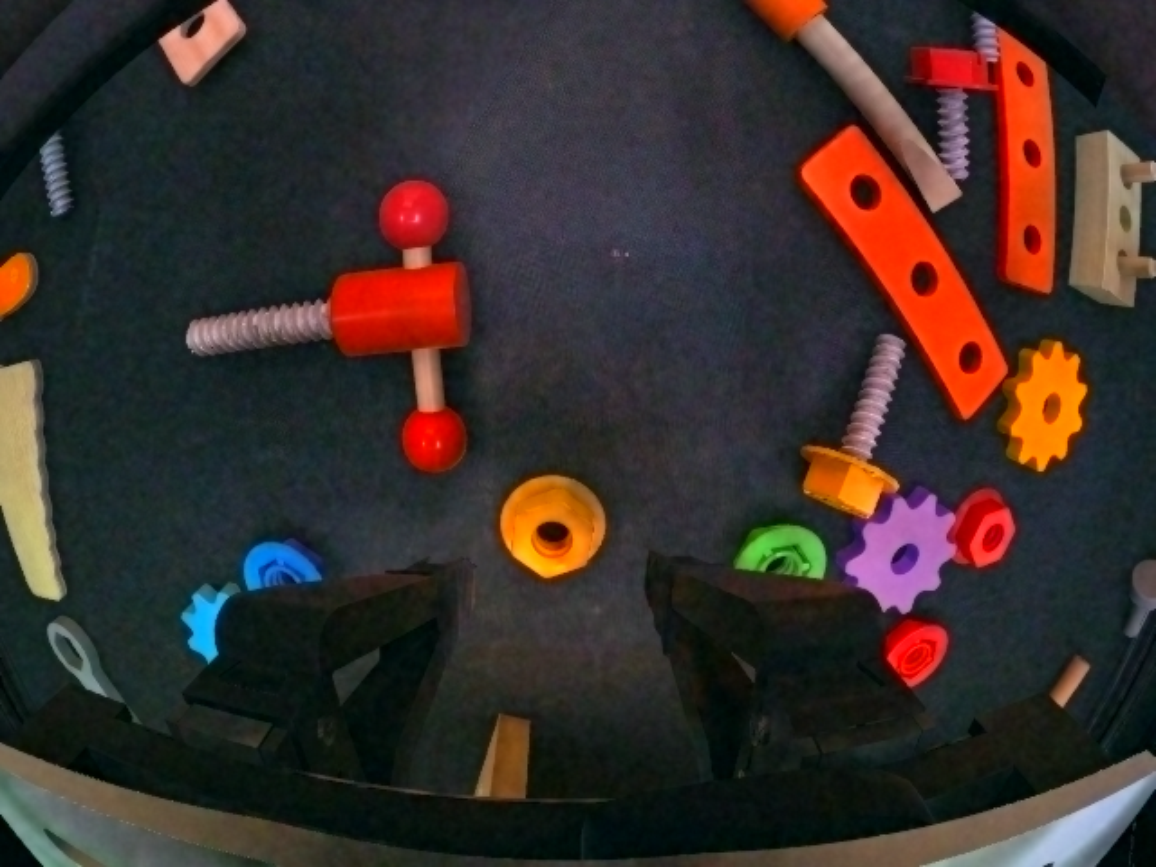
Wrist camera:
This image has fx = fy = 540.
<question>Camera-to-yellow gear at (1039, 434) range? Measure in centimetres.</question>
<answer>16.1 cm</answer>
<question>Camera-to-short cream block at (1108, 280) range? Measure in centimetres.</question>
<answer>13.3 cm</answer>
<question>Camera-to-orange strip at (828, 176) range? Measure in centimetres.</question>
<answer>14.1 cm</answer>
